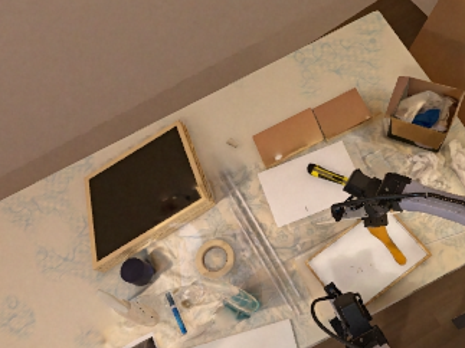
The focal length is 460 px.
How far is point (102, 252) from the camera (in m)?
1.418
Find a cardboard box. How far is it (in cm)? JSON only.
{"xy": [434, 141], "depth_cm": 136.1}
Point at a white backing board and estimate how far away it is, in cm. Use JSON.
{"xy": [360, 246], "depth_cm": 136.4}
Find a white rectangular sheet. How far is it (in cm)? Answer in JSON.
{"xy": [291, 197], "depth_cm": 144.9}
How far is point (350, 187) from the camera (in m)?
1.129
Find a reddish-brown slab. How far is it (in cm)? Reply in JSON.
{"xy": [274, 153], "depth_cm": 149.4}
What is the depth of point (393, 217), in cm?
137.6
